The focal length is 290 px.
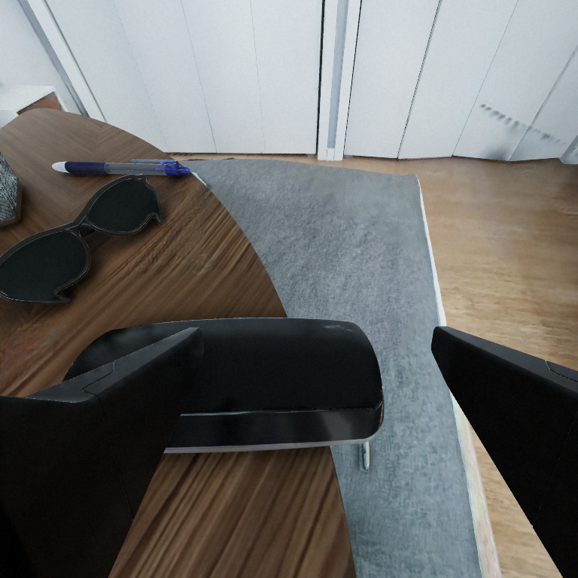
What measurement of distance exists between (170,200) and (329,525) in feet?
0.869

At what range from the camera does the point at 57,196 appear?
10.91 inches

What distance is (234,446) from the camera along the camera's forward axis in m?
0.131

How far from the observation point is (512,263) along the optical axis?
1461 millimetres

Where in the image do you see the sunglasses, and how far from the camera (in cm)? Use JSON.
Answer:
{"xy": [45, 272], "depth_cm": 19.6}

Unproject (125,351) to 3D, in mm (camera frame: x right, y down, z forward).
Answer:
(-85, 32, 150)

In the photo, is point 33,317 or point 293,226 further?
point 293,226

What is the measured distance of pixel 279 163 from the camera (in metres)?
1.235

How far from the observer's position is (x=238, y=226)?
0.244m

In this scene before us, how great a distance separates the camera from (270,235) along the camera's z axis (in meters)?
0.926

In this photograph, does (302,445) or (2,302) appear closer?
(302,445)

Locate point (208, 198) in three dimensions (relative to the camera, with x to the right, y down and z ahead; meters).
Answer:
(-0.074, -0.084, 0.267)

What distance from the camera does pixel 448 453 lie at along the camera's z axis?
0.586 m

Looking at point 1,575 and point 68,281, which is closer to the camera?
point 1,575

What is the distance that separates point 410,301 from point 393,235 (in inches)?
10.04

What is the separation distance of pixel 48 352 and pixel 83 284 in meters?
0.054

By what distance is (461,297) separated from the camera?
1.351 m

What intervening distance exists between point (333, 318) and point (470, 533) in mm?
474
